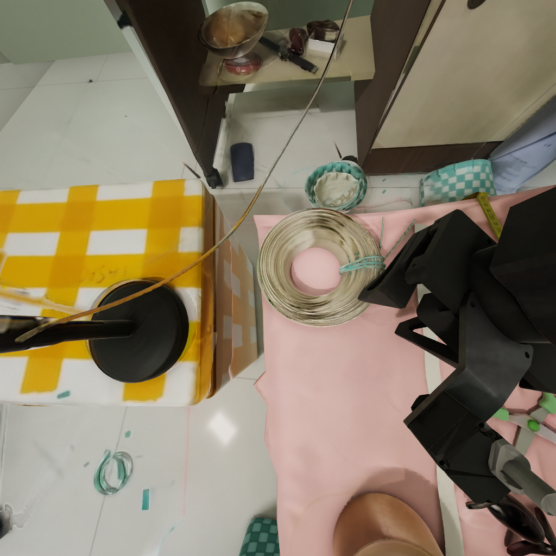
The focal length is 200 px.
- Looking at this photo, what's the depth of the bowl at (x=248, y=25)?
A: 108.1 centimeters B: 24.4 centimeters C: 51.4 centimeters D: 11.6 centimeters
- C: 51.4 centimeters
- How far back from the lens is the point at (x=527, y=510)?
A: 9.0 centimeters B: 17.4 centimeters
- B: 17.4 centimeters
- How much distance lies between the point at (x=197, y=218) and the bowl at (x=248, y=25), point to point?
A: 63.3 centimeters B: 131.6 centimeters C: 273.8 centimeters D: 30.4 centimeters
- A: 63.3 centimeters
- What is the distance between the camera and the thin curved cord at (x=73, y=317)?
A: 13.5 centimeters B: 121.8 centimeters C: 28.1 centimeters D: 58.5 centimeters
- A: 13.5 centimeters
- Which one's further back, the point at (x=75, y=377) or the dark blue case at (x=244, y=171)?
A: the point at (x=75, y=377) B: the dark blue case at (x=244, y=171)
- B: the dark blue case at (x=244, y=171)
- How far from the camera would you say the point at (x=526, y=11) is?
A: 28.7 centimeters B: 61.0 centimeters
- A: 28.7 centimeters
